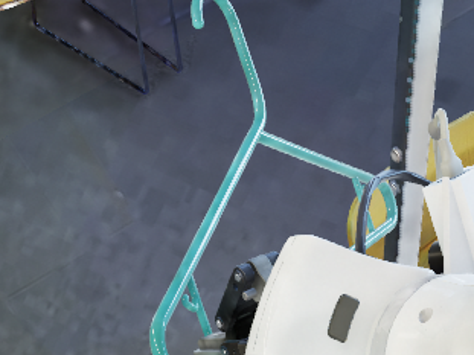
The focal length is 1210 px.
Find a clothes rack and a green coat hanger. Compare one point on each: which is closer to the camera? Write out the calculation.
Clothes rack: pixel (410, 72), depth: about 99.7 cm
Green coat hanger: pixel (211, 218), depth: about 78.8 cm
Comparison: 78.8 < 99.7
Closer to the camera: green coat hanger
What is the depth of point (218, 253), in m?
2.449
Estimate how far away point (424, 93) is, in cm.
101.6
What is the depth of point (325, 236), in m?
2.445
